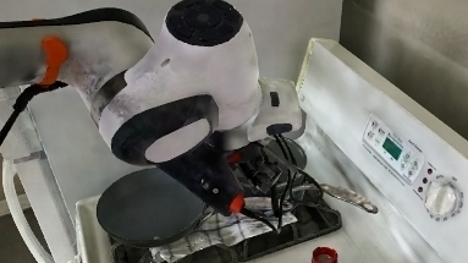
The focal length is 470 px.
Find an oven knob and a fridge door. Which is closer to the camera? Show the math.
Oven knob: pixel (438, 197), depth ~ 68.4 cm
Fridge door: pixel (29, 166), depth ~ 95.2 cm
Comparison: 68.4 < 95.2
Answer: oven knob
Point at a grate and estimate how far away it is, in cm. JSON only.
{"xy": [334, 212], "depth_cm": 92.9}
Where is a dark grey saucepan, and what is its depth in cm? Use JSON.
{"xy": [334, 191], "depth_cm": 80.9}
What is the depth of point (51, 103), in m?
0.89
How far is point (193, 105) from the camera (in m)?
0.44
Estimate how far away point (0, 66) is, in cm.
42.5
